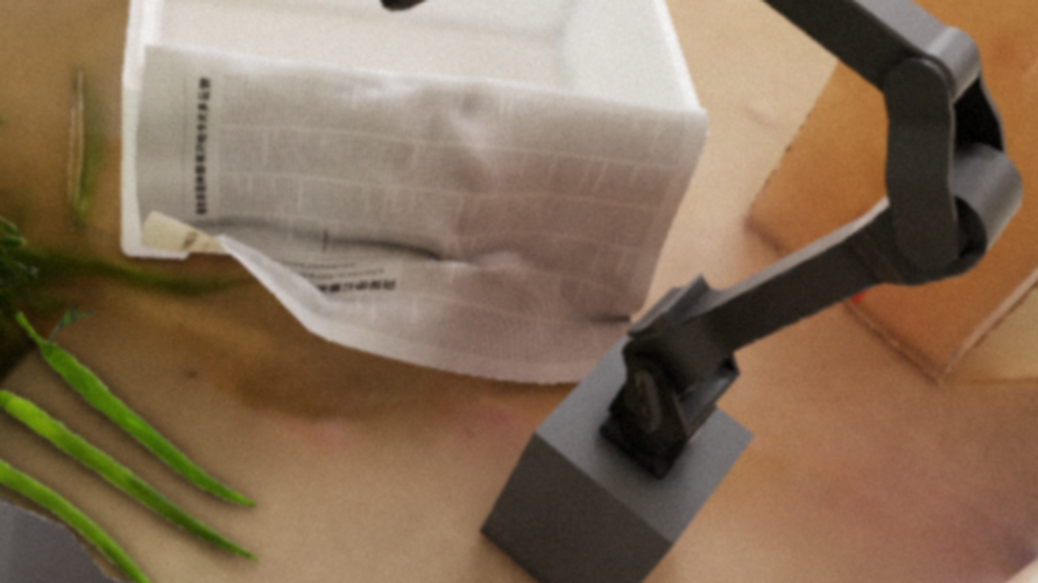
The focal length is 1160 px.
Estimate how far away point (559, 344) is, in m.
1.202
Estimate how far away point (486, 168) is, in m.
1.062
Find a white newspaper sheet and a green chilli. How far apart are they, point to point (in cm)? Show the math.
White newspaper sheet: at (470, 222), depth ~ 108.7 cm
Green chilli: at (69, 362), depth ~ 107.6 cm
Difference in the image plane ~ 39.5 cm
Depth difference = 108.7 - 107.6 = 1.1 cm
Distance = sqrt(difference in the image plane**2 + depth difference**2) = sqrt(39.5**2 + 1.1**2) = 39.5 cm
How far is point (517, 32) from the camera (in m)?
1.513
